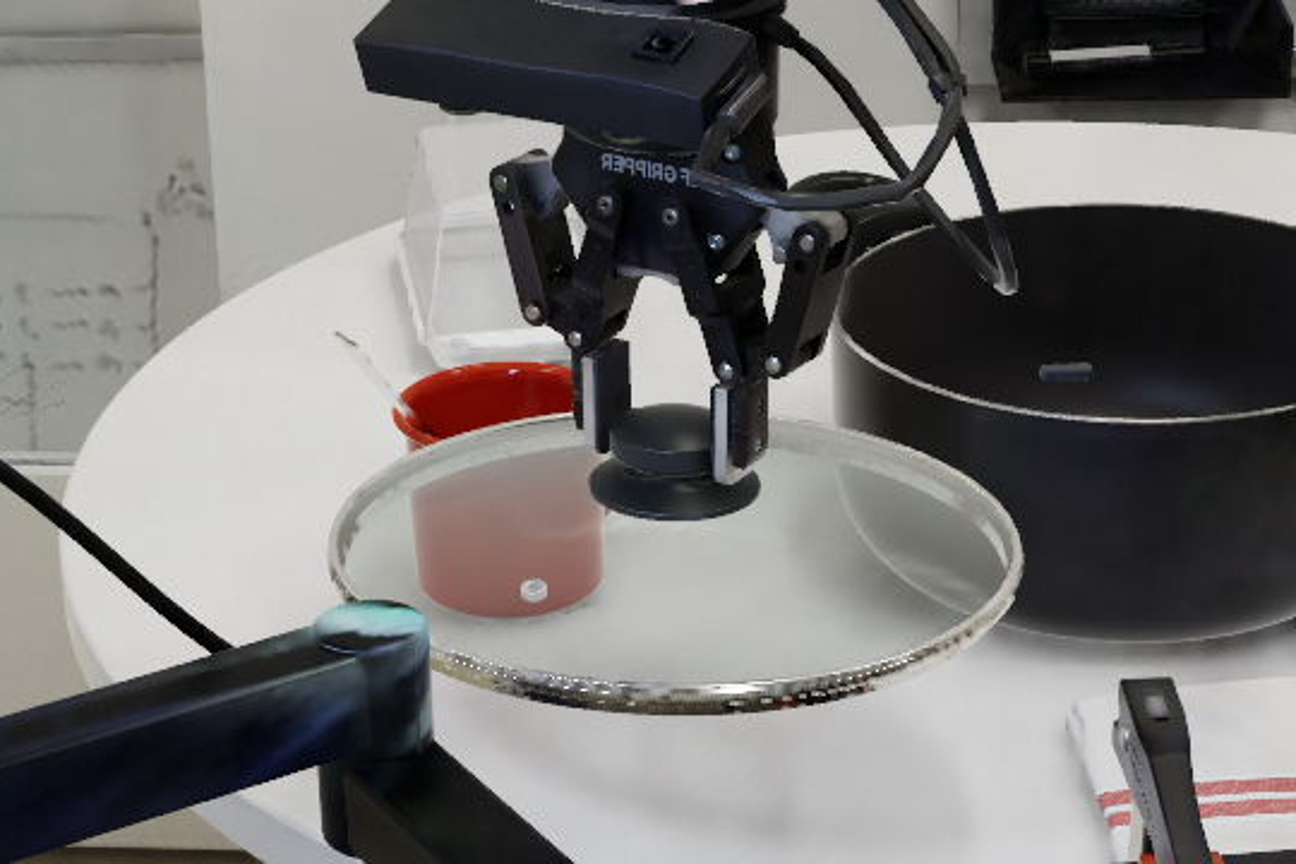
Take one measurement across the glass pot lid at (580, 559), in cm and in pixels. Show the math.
Actual span ≈ 24.4 cm
Opposite edges: (326, 559), (1021, 559)
Span in the image = 1021 − 326 = 695 px
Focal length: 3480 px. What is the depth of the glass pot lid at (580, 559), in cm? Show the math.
Depth = focal length × actual span ÷ span in the image = 3480 × 24.4 ÷ 695 = 122.2 cm
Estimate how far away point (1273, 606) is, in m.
1.377
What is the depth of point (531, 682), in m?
1.141
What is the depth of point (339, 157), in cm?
244.9
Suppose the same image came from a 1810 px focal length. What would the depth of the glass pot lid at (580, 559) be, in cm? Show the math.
Depth = focal length × actual span ÷ span in the image = 1810 × 24.4 ÷ 695 = 63.5 cm
